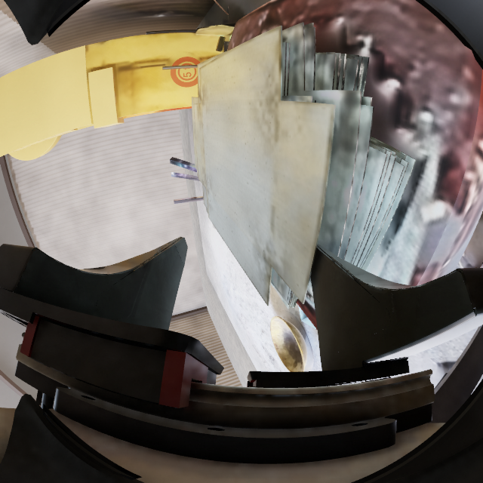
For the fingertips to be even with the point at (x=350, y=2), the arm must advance 9.5 centimetres.
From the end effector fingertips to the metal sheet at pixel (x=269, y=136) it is 6.5 centimetres.
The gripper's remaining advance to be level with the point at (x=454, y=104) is 1.1 centimetres.
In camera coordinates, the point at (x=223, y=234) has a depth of 29.4 centimetres.
